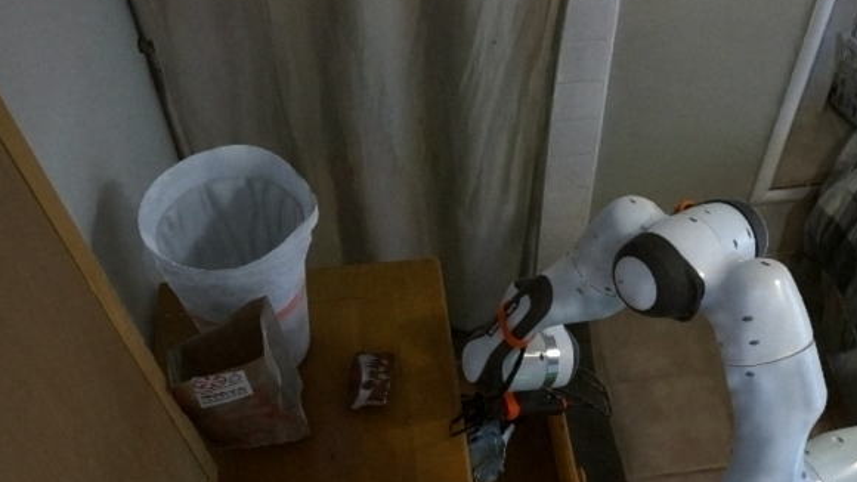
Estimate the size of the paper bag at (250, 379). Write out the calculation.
Actual span: about 18.3 cm
Edges: (180, 408), (292, 363)
Apparent span = sqrt((292 - 180)^2 + (408 - 363)^2) = 121 px
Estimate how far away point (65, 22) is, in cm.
138.5
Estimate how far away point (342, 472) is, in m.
1.51
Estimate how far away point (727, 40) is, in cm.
223.0
